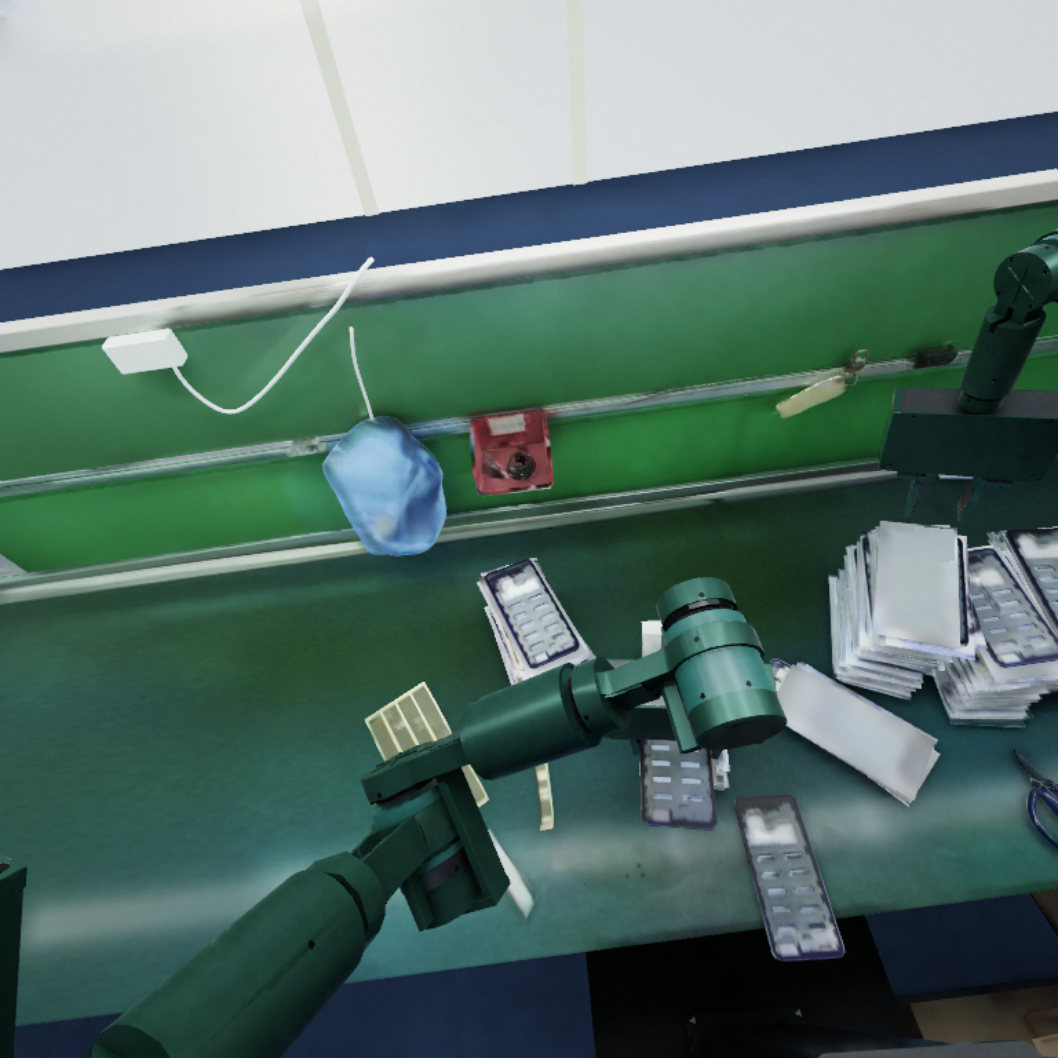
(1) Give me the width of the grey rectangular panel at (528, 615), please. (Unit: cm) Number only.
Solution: 7.6
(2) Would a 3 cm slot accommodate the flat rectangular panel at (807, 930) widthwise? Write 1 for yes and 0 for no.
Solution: 0
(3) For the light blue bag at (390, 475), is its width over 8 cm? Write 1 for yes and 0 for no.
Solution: 1
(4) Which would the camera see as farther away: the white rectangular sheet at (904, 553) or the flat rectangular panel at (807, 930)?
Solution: white rectangular sheet
